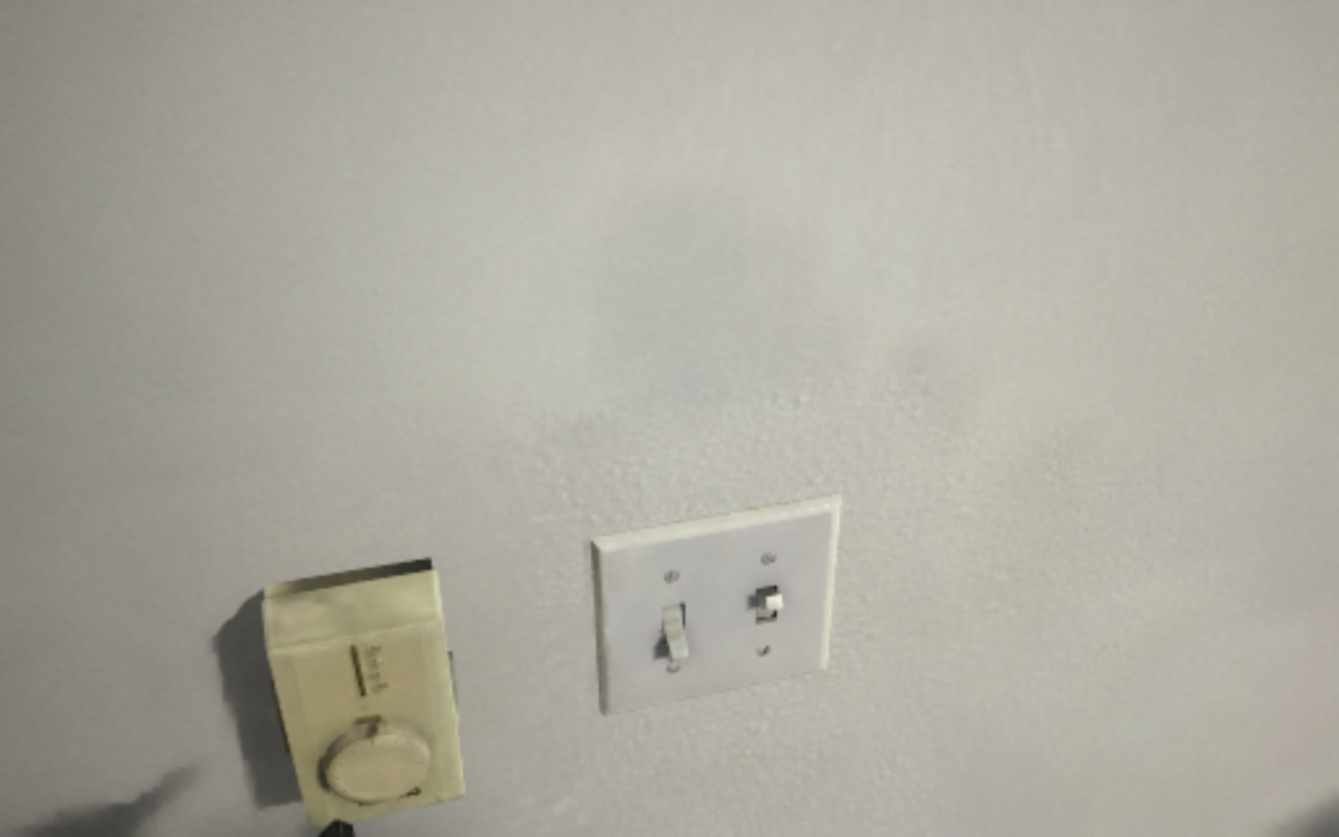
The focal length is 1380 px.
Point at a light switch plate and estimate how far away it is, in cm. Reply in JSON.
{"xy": [733, 563], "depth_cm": 63.1}
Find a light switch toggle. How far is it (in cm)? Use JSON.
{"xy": [670, 613], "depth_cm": 64.0}
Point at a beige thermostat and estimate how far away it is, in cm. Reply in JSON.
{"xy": [390, 670], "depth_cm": 56.5}
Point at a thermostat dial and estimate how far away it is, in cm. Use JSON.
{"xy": [404, 765], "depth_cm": 59.0}
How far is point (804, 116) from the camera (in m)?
0.512
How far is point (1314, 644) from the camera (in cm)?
79.6
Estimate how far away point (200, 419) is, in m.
0.521
